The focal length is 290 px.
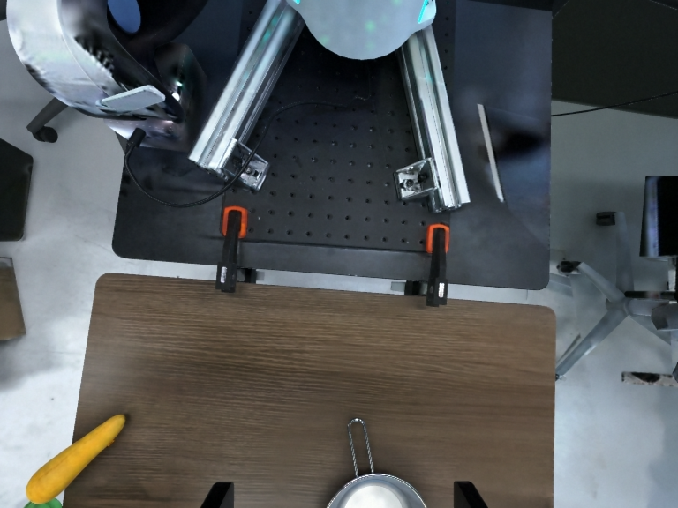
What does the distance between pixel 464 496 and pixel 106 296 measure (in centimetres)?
44.3

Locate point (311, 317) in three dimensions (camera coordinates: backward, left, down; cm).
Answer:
(-38.9, 3.7, 8.6)

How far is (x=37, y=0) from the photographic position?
23.1 cm

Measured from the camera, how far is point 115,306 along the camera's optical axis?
375mm

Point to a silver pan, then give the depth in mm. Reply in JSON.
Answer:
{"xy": [363, 495], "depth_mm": 374}

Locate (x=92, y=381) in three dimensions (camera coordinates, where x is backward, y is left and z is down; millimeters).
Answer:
(-366, 313, 162)

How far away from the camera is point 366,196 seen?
38.9cm

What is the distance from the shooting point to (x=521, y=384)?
1.308 ft

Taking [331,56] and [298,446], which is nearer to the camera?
[298,446]

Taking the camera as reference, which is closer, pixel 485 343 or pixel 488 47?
pixel 485 343

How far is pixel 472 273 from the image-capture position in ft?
1.32

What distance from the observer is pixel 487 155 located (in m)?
0.42

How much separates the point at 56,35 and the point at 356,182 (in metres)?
0.31

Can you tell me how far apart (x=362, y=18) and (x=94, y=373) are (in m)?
0.53

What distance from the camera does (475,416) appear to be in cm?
39.2

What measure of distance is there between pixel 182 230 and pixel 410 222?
304mm

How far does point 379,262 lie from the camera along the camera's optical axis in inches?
15.57

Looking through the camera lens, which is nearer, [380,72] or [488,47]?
[380,72]
